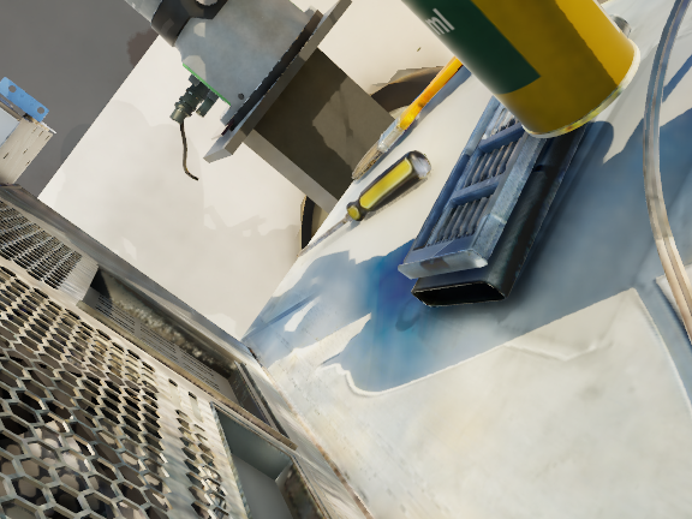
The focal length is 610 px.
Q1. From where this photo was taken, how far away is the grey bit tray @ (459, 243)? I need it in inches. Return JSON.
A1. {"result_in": 11.1}

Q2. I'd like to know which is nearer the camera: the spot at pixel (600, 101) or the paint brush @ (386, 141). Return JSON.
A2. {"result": "spot at pixel (600, 101)"}

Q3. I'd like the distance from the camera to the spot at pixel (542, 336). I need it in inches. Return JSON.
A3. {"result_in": 9.7}

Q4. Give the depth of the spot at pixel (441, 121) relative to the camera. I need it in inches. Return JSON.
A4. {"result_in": 19.7}

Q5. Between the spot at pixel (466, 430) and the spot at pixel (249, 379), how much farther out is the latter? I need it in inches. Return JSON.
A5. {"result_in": 4.7}

